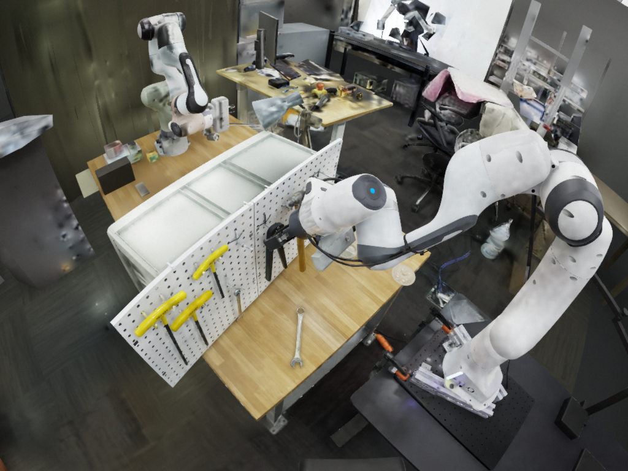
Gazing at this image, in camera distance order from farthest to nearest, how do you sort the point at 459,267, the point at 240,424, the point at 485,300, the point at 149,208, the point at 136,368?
1. the point at 459,267
2. the point at 485,300
3. the point at 136,368
4. the point at 240,424
5. the point at 149,208

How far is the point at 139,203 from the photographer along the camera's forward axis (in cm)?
122.1

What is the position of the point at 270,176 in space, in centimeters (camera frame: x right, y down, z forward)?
(-11.6, -15.5, 81.7)

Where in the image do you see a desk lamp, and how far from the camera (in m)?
(271,108), 0.916 m

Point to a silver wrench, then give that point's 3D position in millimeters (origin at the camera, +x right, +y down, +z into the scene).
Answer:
(294,361), at (-56, 367, 864)

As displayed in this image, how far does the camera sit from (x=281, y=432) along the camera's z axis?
1325mm

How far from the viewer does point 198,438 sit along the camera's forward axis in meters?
1.235

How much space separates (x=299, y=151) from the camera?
91.7cm

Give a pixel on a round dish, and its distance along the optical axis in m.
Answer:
(406, 278), 1.109 m

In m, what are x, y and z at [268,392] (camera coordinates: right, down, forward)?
(-0.126, 0.438, 0.799)

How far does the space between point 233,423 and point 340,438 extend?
521 millimetres

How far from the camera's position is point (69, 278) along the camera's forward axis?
66.37 inches

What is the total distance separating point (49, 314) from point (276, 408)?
165.8 cm

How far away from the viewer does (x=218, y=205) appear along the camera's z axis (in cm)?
70.8

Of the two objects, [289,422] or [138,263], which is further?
[289,422]

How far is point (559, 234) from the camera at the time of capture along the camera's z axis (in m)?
0.379

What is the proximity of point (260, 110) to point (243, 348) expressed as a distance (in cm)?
72.3

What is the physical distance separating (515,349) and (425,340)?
46.2 centimetres

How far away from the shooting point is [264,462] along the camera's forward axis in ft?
3.960

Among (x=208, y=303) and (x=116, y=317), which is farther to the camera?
(x=208, y=303)
